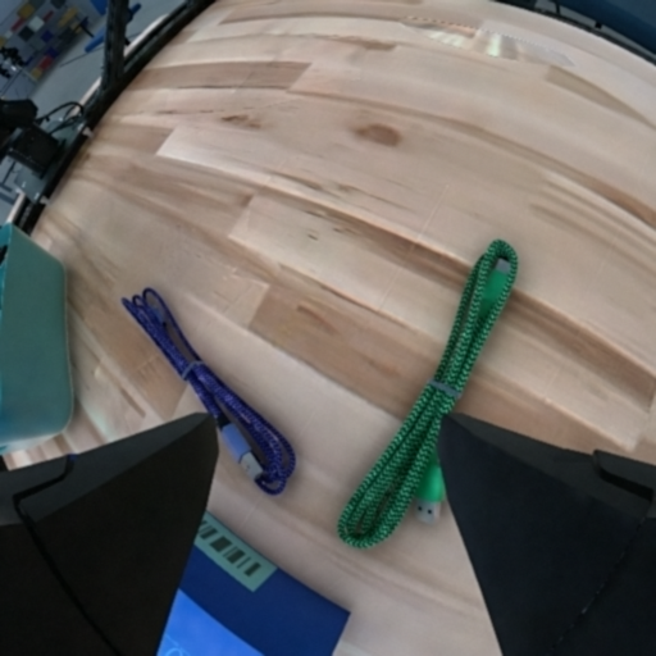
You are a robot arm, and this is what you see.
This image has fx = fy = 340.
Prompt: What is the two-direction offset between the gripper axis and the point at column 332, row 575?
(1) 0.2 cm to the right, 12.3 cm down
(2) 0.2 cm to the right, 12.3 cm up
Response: (1)

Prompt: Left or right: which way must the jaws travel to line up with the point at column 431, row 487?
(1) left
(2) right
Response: (2)

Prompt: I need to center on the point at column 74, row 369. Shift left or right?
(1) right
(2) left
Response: (2)

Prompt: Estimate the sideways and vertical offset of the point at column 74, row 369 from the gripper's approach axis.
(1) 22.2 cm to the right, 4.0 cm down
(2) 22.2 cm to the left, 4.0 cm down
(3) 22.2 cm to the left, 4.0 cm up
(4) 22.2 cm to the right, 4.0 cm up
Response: (2)

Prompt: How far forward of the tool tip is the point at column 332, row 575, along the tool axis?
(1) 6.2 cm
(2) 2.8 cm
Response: (1)

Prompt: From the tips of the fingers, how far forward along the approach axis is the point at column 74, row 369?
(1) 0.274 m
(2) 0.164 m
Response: (2)

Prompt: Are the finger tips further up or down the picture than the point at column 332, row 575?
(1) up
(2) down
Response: (1)

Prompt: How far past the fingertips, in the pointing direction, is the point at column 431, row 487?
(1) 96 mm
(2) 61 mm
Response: (2)

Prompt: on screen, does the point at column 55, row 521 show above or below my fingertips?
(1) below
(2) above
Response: (1)

